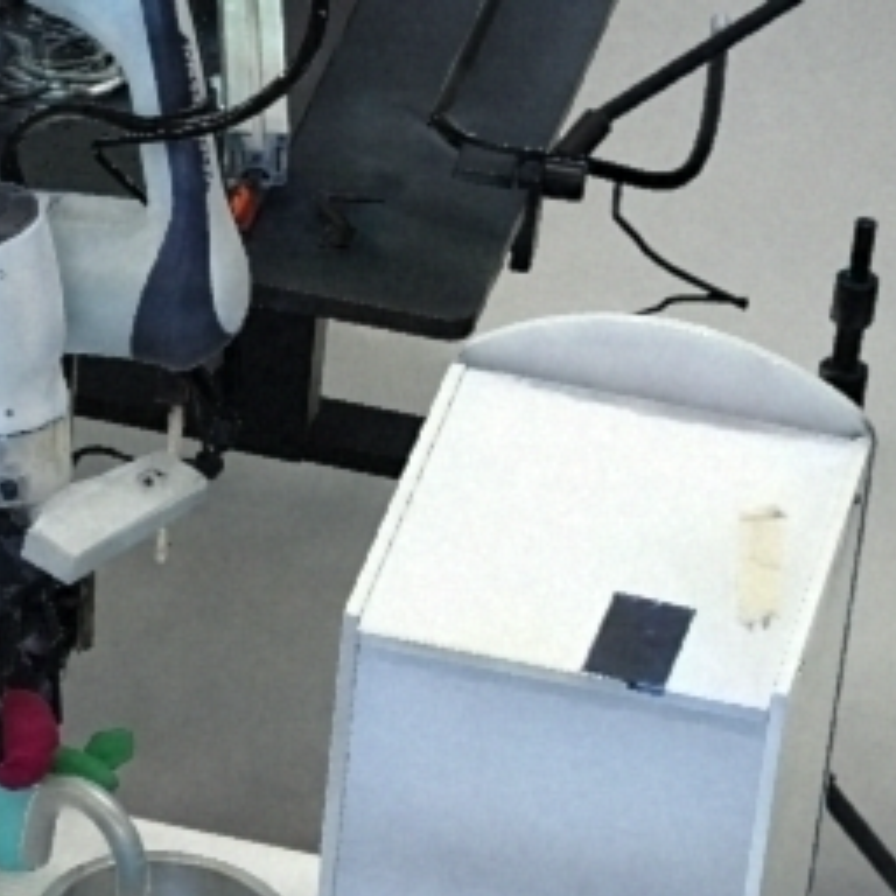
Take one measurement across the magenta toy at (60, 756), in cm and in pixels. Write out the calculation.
Actual size ≈ 7.5 cm
Edge pixels: (4, 735), (118, 778)
Size in the image = √((118 - 4)² + (778 - 735)²) = 122 px
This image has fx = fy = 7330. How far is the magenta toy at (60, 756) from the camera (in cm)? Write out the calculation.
Distance = focal length × actual size / size in the image = 7330 × 7.5 / 122 = 450.6 cm
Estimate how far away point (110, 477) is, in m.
4.387
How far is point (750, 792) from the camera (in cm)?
416.8
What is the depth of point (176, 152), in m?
4.343
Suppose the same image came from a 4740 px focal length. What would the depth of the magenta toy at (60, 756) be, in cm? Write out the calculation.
Distance = focal length × actual size / size in the image = 4740 × 7.5 / 122 = 291.4 cm
